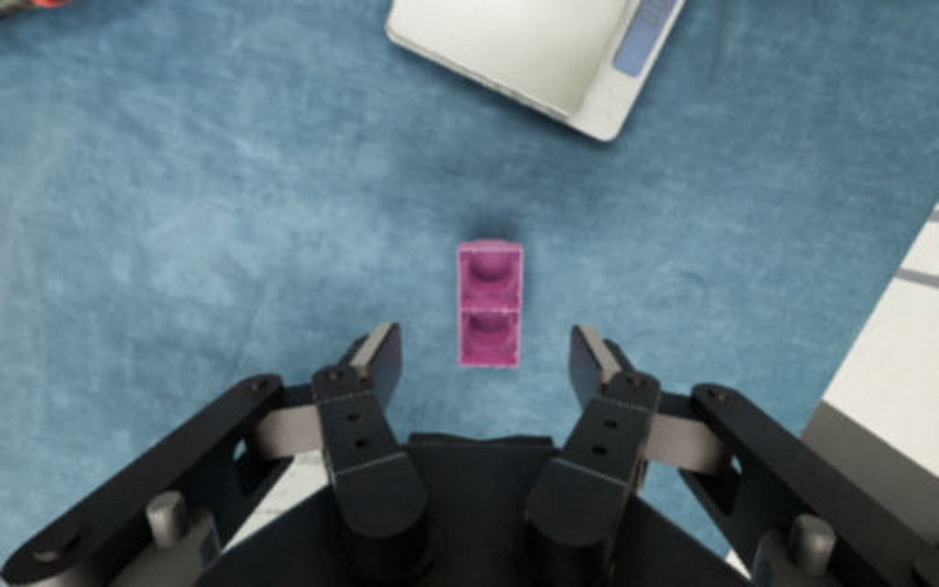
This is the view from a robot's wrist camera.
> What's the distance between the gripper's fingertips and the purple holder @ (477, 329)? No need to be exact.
Approximately 9 cm
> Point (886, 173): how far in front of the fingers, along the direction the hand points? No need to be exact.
Approximately 9 cm
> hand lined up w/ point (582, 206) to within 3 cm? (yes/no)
No
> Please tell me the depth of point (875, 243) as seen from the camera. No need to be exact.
Approximately 22 cm
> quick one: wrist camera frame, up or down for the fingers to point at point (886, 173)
Up
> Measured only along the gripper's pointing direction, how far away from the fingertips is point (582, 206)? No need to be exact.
Approximately 9 cm
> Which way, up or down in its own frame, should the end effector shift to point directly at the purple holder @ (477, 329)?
Down
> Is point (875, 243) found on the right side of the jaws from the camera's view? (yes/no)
Yes
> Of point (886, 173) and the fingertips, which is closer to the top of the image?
Point (886, 173)
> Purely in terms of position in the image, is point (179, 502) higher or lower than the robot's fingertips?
Lower
